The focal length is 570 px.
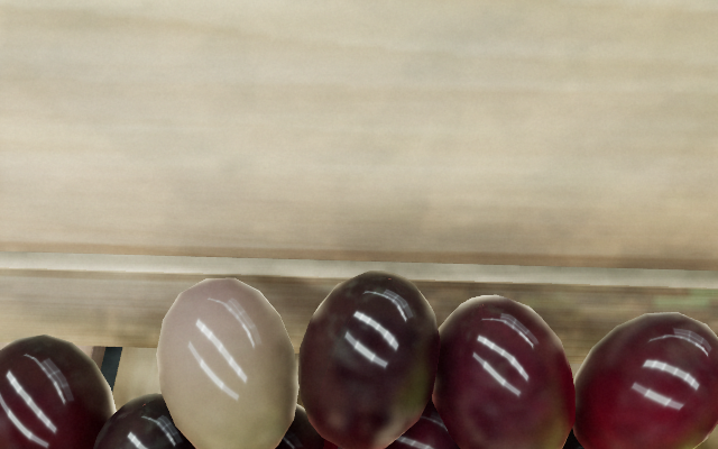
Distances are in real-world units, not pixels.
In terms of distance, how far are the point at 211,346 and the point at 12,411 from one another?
0.04 metres

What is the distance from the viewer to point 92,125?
0.06 metres

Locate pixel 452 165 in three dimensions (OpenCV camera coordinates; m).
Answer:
(0.011, -0.007, 0.065)

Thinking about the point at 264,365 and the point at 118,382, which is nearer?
the point at 264,365

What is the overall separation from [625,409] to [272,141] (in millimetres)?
63

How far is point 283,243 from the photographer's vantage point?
8.8 cm

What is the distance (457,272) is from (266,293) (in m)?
0.04

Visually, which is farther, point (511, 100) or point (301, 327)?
point (301, 327)

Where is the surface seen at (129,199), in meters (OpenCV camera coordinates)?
(-0.031, -0.003, 0.077)

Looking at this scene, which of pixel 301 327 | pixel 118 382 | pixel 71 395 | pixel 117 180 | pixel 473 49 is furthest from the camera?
pixel 118 382

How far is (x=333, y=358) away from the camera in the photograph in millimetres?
71

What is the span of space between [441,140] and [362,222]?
0.02 m

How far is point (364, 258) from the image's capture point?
92mm

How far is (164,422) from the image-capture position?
0.09 metres

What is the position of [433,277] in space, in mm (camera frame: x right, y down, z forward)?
(13, 9, 100)

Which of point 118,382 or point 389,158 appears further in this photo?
point 118,382

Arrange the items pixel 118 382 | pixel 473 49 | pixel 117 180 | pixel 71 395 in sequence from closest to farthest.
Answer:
pixel 473 49
pixel 117 180
pixel 71 395
pixel 118 382

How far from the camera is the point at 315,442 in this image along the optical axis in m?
0.10

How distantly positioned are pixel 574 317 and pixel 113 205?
0.288 feet

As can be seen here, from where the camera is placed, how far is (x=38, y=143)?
65mm

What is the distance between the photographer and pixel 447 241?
0.277 feet

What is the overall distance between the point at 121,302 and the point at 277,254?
4.8 centimetres

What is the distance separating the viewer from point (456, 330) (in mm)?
81
